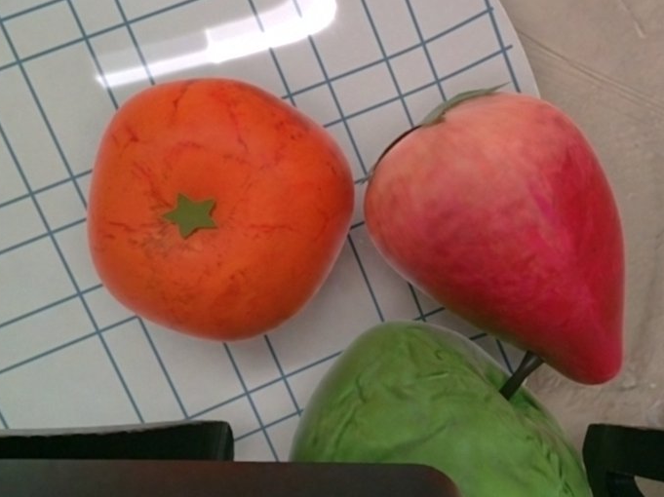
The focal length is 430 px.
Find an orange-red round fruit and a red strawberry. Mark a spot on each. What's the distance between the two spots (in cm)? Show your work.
Orange-red round fruit: pixel (203, 179), depth ≈ 8.1 cm
Red strawberry: pixel (553, 258), depth ≈ 7.9 cm
Gap in the image plane ≈ 6.7 cm
Depth gap = 8.1 - 7.9 = 0.2 cm
Straight-line distance = √(gap in the image plane² + depth gap²) = √(6.7² + 0.2²) = 6.7 cm
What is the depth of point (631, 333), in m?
0.152
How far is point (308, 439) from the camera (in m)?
0.088
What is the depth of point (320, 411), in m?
0.090
